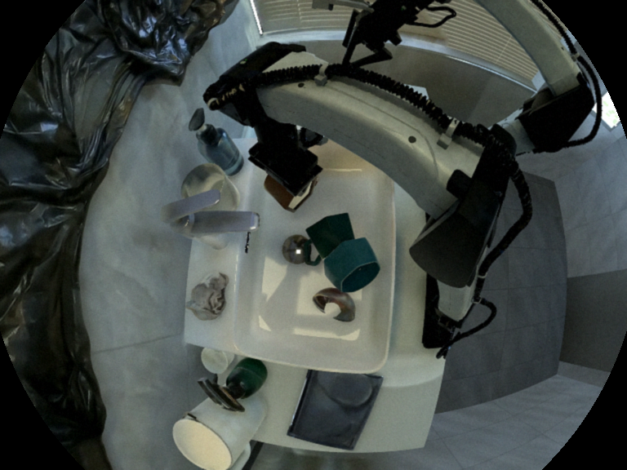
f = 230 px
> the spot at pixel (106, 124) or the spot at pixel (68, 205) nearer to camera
spot at pixel (68, 205)
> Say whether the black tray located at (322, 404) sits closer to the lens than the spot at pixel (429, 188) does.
no
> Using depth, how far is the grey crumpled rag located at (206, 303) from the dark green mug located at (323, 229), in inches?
10.6
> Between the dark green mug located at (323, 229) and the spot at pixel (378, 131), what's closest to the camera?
spot at pixel (378, 131)
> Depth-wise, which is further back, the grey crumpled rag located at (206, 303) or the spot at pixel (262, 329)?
spot at pixel (262, 329)
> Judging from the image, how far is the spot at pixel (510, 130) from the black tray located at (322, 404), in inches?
26.4
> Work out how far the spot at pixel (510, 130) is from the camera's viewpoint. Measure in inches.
8.5
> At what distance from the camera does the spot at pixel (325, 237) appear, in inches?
17.1
